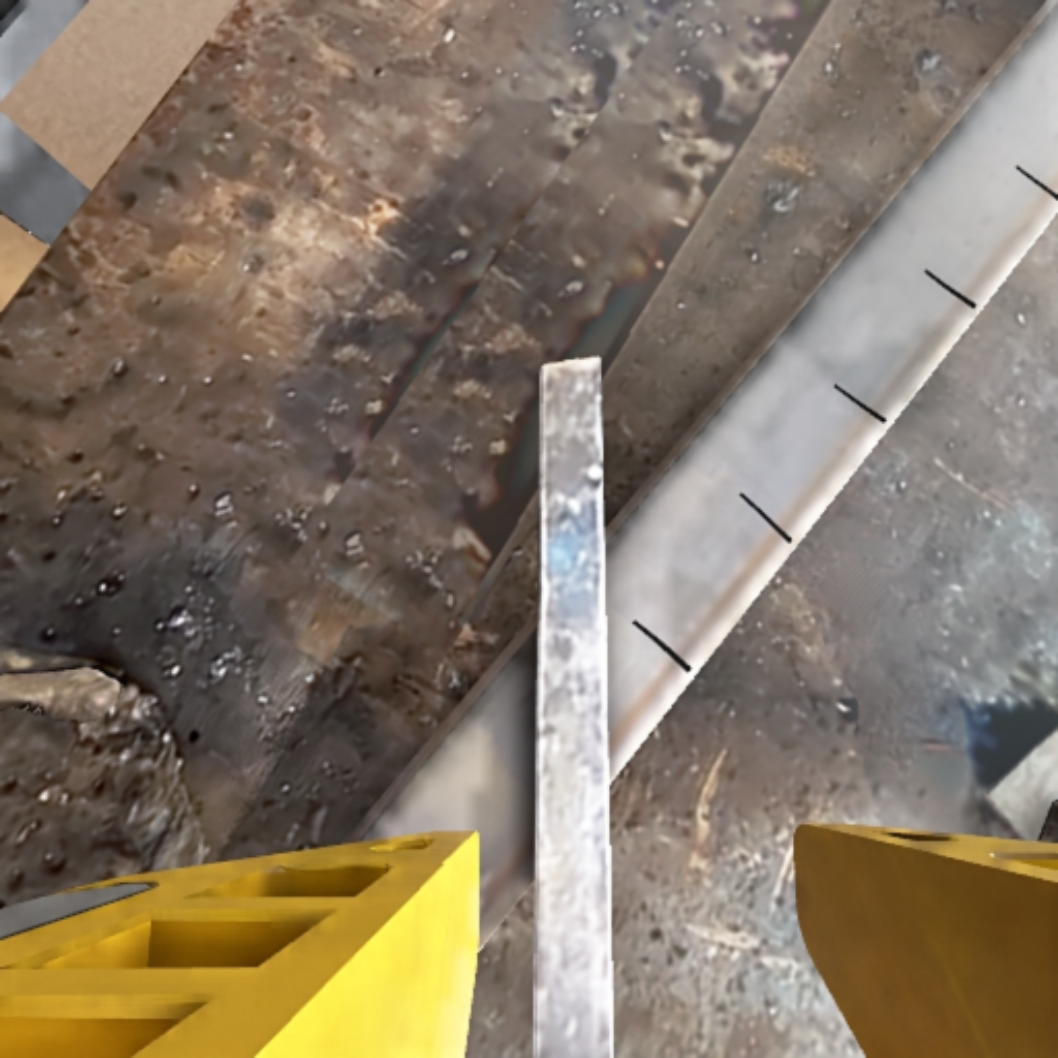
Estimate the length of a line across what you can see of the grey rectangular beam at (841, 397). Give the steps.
Actual size ≈ 5.8 cm
Opposite edges: (764, 337), (885, 431)
Apparent size = √((885 - 764)² + (431 - 337)²) = 153 px
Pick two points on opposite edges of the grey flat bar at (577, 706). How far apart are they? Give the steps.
Actual size ≈ 2.0 cm
Opposite edges: (535, 706), (607, 706)
Apparent size = 607 - 535 = 72 px
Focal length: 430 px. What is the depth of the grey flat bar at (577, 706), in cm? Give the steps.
Depth = focal length × actual size / apparent size = 430 × 2.0 / 72 = 11.9 cm
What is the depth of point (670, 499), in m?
0.14
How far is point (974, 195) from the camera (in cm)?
15.0
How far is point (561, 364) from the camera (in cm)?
13.3
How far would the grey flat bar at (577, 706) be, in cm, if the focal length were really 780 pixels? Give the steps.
Depth = focal length × actual size / apparent size = 780 × 2.0 / 72 = 21.7 cm
